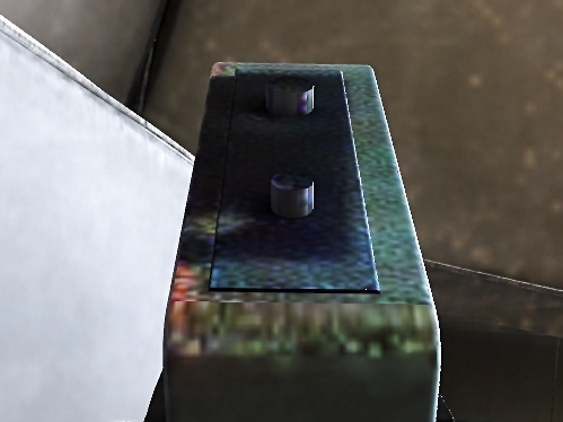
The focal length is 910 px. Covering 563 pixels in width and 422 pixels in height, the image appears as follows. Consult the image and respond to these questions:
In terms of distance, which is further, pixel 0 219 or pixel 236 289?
pixel 0 219

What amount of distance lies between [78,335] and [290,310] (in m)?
0.186

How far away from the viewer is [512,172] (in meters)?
0.506

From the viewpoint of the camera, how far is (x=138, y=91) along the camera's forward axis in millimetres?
540

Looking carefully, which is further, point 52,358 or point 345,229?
point 52,358

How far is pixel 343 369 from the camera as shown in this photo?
13.5 centimetres

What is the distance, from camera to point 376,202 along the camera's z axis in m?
0.168

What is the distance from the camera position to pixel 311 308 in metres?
0.138

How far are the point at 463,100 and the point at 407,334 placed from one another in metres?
0.390

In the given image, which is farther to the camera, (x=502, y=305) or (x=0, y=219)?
(x=502, y=305)

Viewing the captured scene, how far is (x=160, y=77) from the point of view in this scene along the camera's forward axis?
538mm

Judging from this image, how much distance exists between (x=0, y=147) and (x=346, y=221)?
0.497 ft

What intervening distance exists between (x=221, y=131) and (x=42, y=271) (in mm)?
121

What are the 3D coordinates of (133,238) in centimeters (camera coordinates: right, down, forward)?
(-5.5, 1.0, 33.9)

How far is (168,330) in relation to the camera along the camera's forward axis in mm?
135

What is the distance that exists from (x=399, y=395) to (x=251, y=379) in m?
0.023

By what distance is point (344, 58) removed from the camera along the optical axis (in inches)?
20.19

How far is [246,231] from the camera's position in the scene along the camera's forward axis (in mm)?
156

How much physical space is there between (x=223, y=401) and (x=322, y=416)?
0.015 meters

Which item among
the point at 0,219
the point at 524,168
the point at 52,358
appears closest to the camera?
the point at 0,219

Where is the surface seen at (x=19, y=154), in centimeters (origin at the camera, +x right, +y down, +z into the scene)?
(-8.1, -1.8, 28.2)

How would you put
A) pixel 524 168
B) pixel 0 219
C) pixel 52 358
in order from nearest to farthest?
pixel 0 219, pixel 52 358, pixel 524 168

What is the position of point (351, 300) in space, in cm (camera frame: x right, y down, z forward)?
(1.1, 1.4, 14.0)
